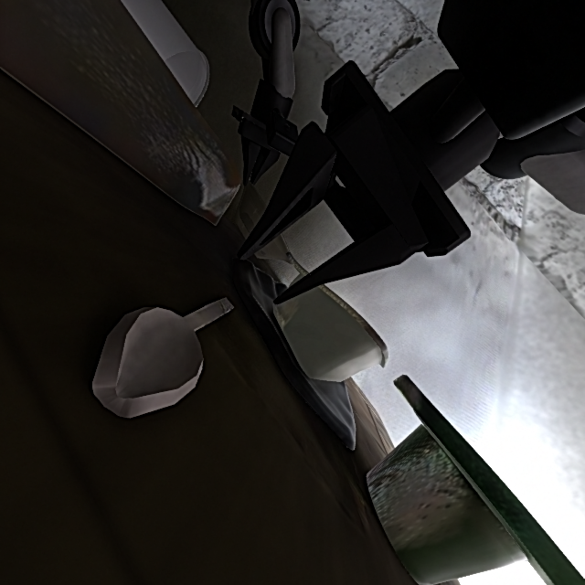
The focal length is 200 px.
Operator: Distance of pixel (x=334, y=355) from camera < 41 cm? Reply YES or NO.
Robot: YES
Operator: Can you tell me whether the crumpled dark sheet at (x=320, y=402) or the spoon at (x=170, y=359) is closer to the camera? Reply in plain English.
Robot: The nearer one is the spoon.
Operator: What is the distance between the camera and pixel (x=214, y=145)? Reply in plain English.
Robot: Approximately 20 cm.
Operator: Pixel (x=400, y=237) or the small green pot at (x=435, y=544): which one is nearer the camera? Reply in plain English.
Robot: Pixel (x=400, y=237).
Operator: depth of the rectangular container at (x=323, y=356)
Reply in plain English.
Robot: Roughly 20 cm.
Operator: is the camera less than 6.3 cm away from pixel (x=175, y=322)
Reply YES or NO.
Robot: NO
Operator: Pixel (x=338, y=276) and pixel (x=119, y=67): which is further from the camera? Reply in plain English.
Robot: Pixel (x=119, y=67) is further.
Operator: How far is pixel (x=289, y=335) from where the picture was taken? Reply in plain English.
Robot: Around 22 cm.
